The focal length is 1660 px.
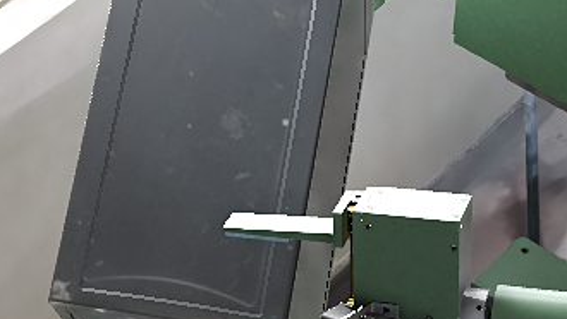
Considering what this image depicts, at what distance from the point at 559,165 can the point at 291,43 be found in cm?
168.3

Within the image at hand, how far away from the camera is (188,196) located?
3.918ft

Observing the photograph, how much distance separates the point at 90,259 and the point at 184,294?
2.88 inches

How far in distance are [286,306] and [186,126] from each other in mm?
154

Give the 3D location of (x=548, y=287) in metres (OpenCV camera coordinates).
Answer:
(0.372, 0.180, 2.350)

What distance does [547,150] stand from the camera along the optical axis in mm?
2868

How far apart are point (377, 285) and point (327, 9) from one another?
0.794 feet

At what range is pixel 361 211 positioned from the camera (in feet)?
3.533

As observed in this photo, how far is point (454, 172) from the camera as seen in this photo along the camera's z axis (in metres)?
2.733

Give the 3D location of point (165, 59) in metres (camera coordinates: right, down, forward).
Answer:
(-0.087, -0.074, 1.229)

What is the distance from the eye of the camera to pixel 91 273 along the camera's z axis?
3.870 ft

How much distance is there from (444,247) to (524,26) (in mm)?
509

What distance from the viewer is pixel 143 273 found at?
117.8cm

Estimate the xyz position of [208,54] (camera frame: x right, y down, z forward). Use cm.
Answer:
(-5.5, -7.8, 122.8)

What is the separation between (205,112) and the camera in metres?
1.214

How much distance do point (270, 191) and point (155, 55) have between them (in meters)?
0.137

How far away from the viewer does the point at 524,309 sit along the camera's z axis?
1076mm

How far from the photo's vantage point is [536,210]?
102.95 inches
